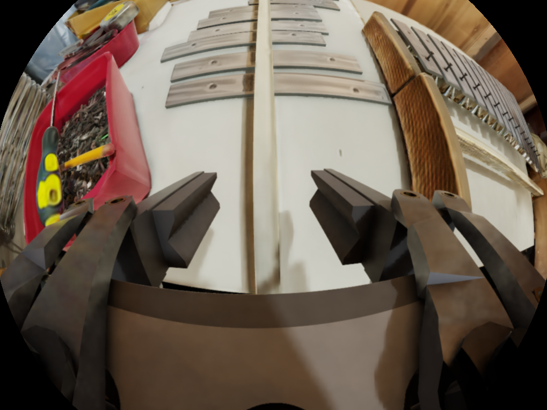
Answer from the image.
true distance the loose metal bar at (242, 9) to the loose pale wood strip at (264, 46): 0.19 m
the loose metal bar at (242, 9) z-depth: 0.21 m
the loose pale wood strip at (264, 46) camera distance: 0.14 m
